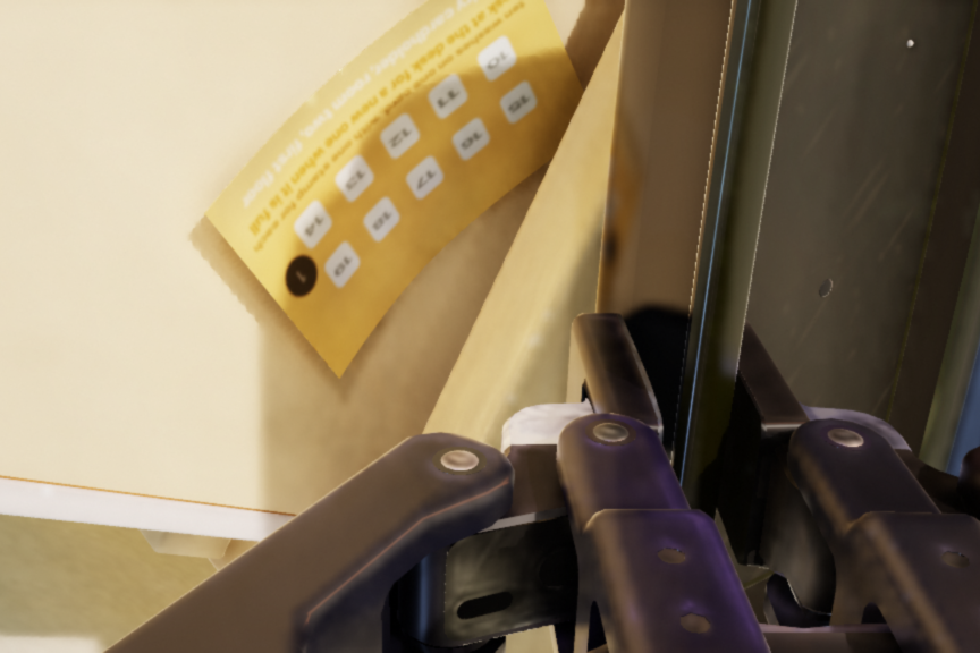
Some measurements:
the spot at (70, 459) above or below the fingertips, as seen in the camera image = below
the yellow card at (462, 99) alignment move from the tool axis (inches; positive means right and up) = (-1, 1)
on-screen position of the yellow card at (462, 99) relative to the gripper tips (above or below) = above
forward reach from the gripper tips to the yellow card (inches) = 3
